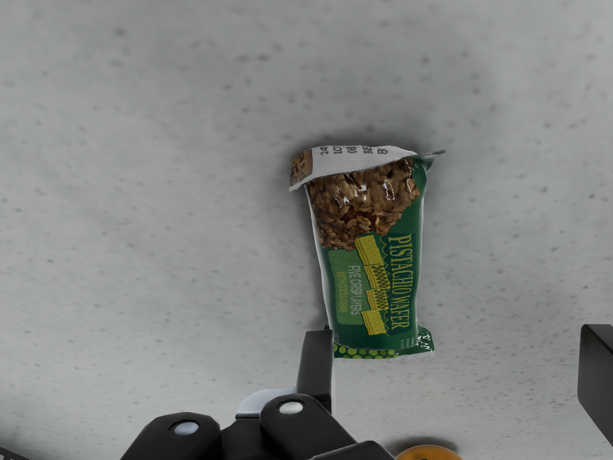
**the spot at pixel (519, 376) further than 88 cm from cam**
no

**the green packet at (364, 315) further than 10 cm from cam**
yes

**the spot at pixel (241, 273) further than 66 cm from cam**
no

**the spot at pixel (287, 207) further than 50 cm from cam**
no

**the spot at pixel (591, 220) further than 57 cm from cam**
no

